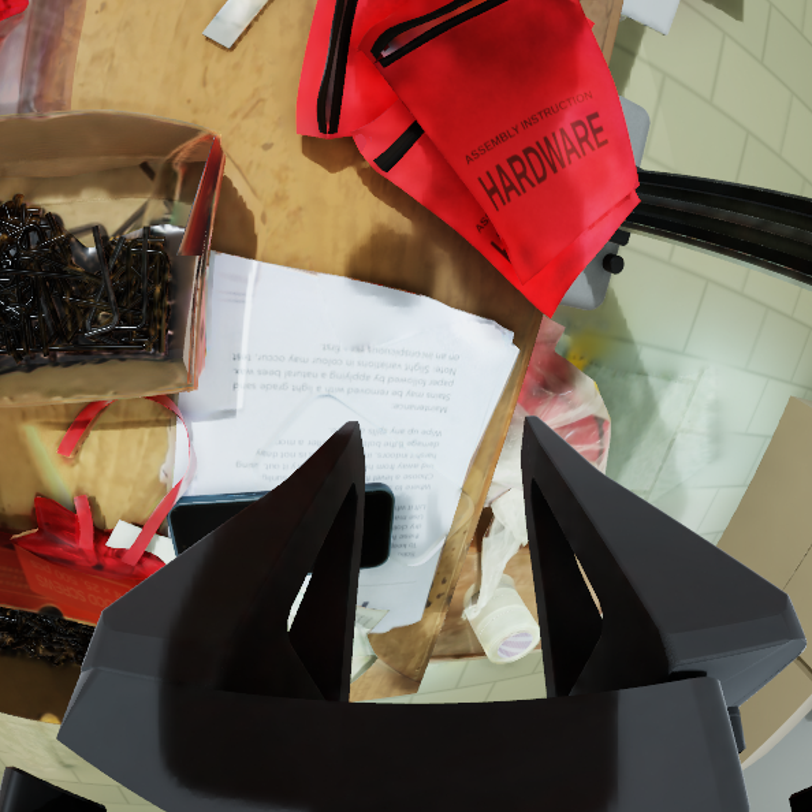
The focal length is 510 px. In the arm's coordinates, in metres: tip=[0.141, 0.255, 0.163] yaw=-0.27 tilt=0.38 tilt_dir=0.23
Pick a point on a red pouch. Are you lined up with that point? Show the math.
Red pouch: at (561, 153)
Where the gripper would land: (323, 270)
Gap right in the picture ≈ 0.143 m
Gap up in the picture ≈ 0.069 m
Picture right, in the arm's axes = (cos(yaw), sin(yaw)) = (cos(-0.27), sin(-0.27)) = (0.964, -0.267)
Picture up, in the arm's axes = (-sin(yaw), cos(yaw)) = (0.267, 0.964)
Move = gap right · picture right + gap up · picture up = 0.143 · (0.964, -0.267) + 0.069 · (0.267, 0.964) = (0.156, 0.028) m
Target = tip + move = (0.141, 0.255) + (0.156, 0.028) = (0.297, 0.283) m
Length of the move = √(0.156² + 0.028²) = 0.158 m
Lined up (within 0.02 m)? 0.158 ≥ 0.02, so no
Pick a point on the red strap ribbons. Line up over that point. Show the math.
Red strap ribbons: at (78, 551)
Where the gripper would land: (323, 270)
Gap right in the picture ≈ -0.215 m
Gap up in the picture ≈ -0.153 m
Picture right, in the arm's axes = (cos(yaw), sin(yaw)) = (cos(-0.27), sin(-0.27)) = (0.964, -0.267)
Picture up, in the arm's axes = (-sin(yaw), cos(yaw)) = (0.267, 0.964)
Move = gap right · picture right + gap up · picture up = -0.215 · (0.964, -0.267) + (-0.153) · (0.267, 0.964) = (-0.248, -0.090) m
Target = tip + move = (0.141, 0.255) + (-0.248, -0.090) = (-0.107, 0.165) m
Length of the move = √((-0.248)² + (-0.090)²) = 0.264 m
Lined up before the move (within 0.02 m)? 0.264 ≥ 0.02, so no
